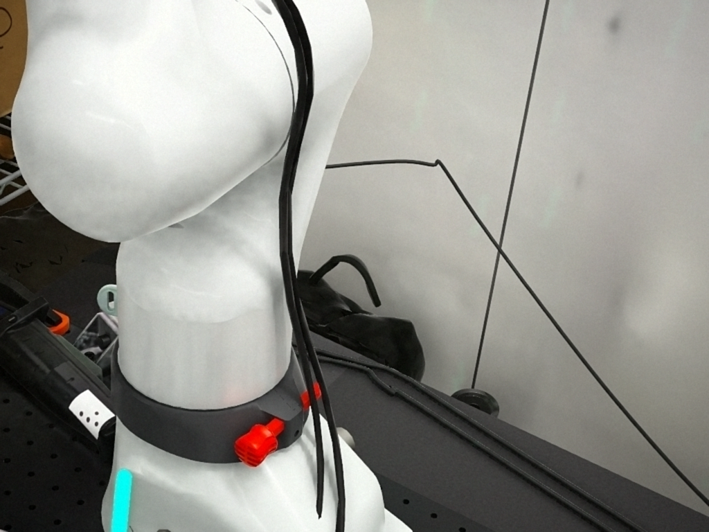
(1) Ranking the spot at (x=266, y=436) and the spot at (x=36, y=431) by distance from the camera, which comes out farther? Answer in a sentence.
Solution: I think the spot at (x=36, y=431).
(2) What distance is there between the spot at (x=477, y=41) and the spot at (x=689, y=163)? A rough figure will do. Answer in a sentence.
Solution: It comes to 0.32 meters.
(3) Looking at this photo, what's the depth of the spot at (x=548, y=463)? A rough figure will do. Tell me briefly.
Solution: Close to 1.02 meters.
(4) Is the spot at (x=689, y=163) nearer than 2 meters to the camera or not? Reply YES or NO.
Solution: YES
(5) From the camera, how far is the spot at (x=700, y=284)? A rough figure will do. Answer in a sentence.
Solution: I'd estimate 1.60 meters.
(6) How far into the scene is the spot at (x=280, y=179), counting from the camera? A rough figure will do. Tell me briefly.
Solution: Roughly 0.69 meters.
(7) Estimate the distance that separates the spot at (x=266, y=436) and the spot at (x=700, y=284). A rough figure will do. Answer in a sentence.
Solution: It's about 1.02 meters.
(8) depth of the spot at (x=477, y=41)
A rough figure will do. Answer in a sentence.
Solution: It's roughly 1.59 meters from the lens.
